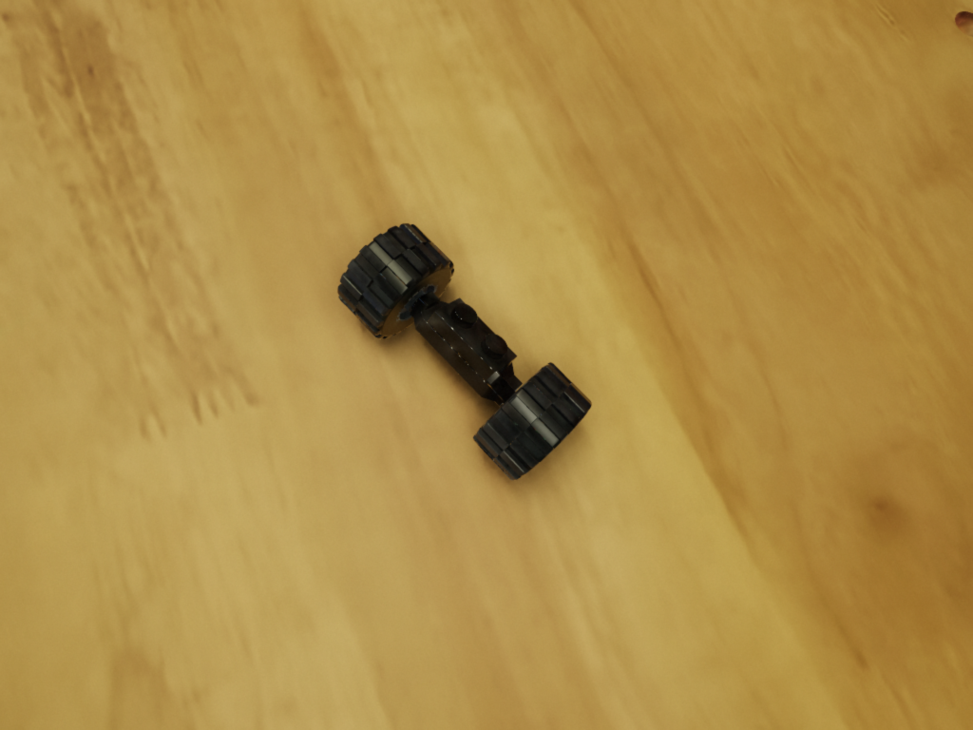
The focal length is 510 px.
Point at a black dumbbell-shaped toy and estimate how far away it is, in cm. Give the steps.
Location: (384, 300)
Edges: (361, 249), (556, 445)
Apparent size = sqrt((556 - 361)**2 + (445 - 249)**2) = 276 px
Real size ~ 4.8 cm
Depth = focal length * real size / apparent size = 510 * 4.8 / 276 = 8.9 cm
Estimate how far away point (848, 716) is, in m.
0.10
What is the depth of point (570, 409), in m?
0.09
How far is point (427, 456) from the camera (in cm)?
10.2
